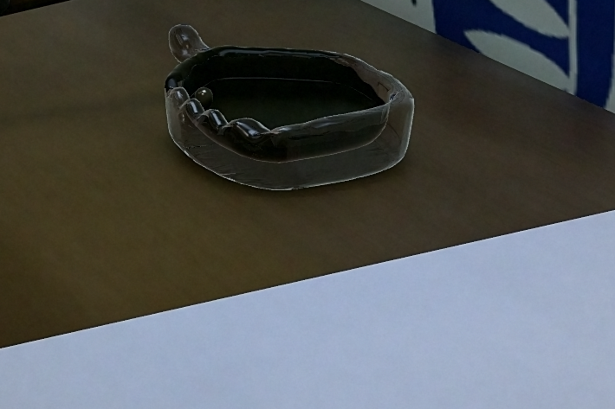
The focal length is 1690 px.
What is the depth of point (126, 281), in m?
0.408
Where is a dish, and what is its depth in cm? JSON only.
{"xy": [277, 120], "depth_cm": 48.8}
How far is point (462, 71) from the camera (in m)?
0.576
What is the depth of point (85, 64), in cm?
57.1
